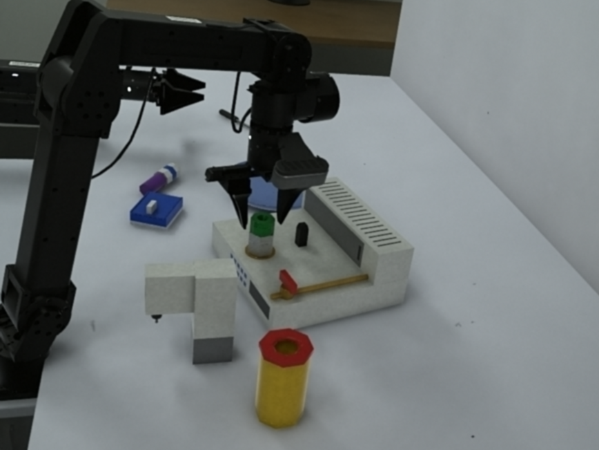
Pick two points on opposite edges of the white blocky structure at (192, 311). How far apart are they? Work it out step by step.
True size ≈ 10.2 cm
Endpoints: (145, 311), (235, 311)
Size in the image = 235 - 145 = 90 px
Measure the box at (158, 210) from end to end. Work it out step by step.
True size ≈ 7.2 cm
Endpoints: (134, 206), (178, 214)
Size in the image = √((178 - 134)² + (214 - 206)²) = 45 px
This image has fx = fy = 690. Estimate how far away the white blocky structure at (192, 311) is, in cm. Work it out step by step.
Distance from the camera = focal length × true size / size in the image = 690 × 10.2 / 90 = 78.2 cm
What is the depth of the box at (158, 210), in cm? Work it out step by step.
Distance from the camera = focal length × true size / size in the image = 690 × 7.2 / 45 = 110.4 cm
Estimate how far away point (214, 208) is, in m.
1.187
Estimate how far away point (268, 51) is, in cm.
82.2
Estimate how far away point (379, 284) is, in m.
0.970
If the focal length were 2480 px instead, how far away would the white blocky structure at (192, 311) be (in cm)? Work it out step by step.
Distance from the camera = focal length × true size / size in the image = 2480 × 10.2 / 90 = 281.1 cm
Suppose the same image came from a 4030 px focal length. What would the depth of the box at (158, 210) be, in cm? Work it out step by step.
Distance from the camera = focal length × true size / size in the image = 4030 × 7.2 / 45 = 644.8 cm
